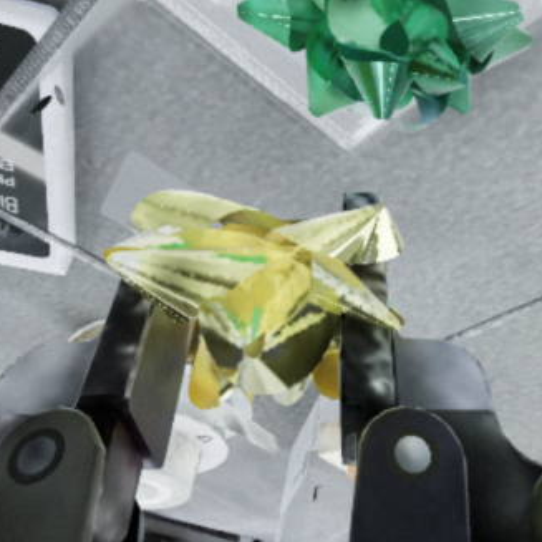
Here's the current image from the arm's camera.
depth to the gold bow located at column 249, row 315: 0.07 m
the gold bow located at column 249, row 315 distance from the green bow located at column 405, row 37: 0.09 m
depth order the green bow located at column 405, row 37 vs the point at column 105, row 536 - farther: the green bow located at column 405, row 37
the point at column 304, row 459 or the point at column 27, row 526 farther away: the point at column 304, row 459
the point at column 304, row 459–the point at column 209, row 330 distance: 0.25 m
farthest of the point at column 125, row 539 and the point at column 35, row 5: the point at column 35, row 5
